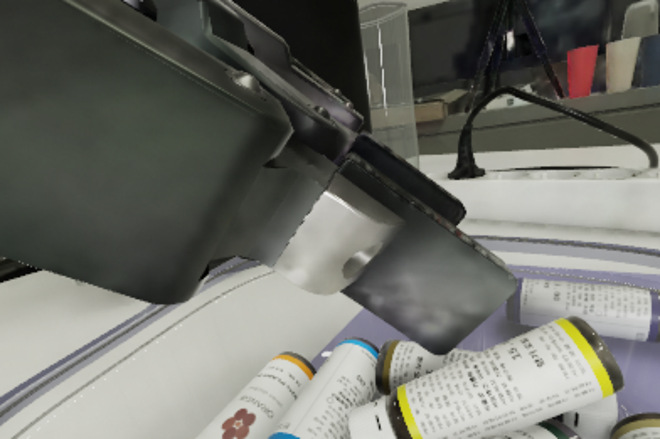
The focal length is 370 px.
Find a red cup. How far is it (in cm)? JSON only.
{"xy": [583, 59], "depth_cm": 117.3}
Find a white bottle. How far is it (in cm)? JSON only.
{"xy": [430, 433], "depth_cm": 10.9}
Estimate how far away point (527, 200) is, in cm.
33.8
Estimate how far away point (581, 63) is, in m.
1.179
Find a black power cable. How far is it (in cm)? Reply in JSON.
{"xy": [644, 147], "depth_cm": 28.9}
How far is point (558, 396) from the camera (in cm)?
10.2
